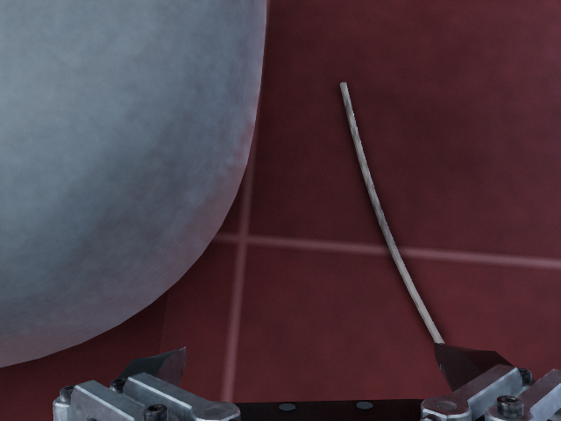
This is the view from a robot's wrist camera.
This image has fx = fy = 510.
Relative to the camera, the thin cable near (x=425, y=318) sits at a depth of 43 centimetres.
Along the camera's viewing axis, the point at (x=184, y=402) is 12 centimetres out.
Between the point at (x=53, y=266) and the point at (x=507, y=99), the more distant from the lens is the point at (x=507, y=99).
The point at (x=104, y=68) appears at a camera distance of 22 centimetres.
